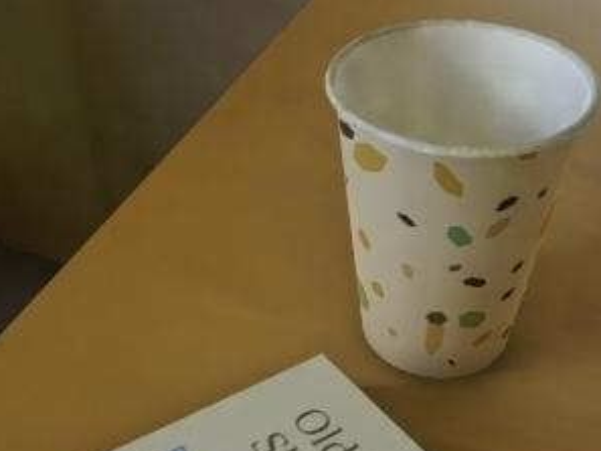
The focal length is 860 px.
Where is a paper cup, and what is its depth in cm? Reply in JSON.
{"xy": [438, 112], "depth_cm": 33.1}
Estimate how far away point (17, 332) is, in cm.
34.9
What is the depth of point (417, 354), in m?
0.317
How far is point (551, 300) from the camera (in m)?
0.358
